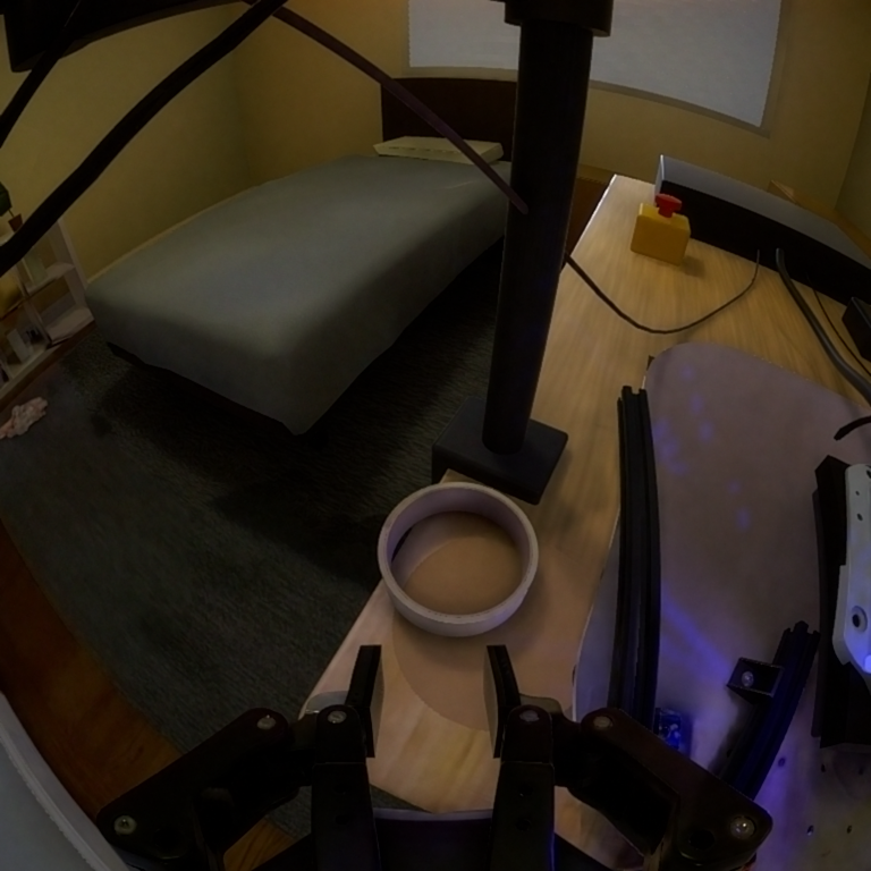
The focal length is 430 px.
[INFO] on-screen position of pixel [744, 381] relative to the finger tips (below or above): above
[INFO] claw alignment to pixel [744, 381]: right 30.1 centimetres; up 12.3 centimetres
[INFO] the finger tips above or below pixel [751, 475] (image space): below
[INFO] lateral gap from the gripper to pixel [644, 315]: right 23.0 centimetres
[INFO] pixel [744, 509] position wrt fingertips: right 22.1 centimetres; up 2.4 centimetres; forward 11.5 centimetres
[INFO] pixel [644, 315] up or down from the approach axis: up
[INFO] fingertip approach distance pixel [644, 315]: 29.9 centimetres
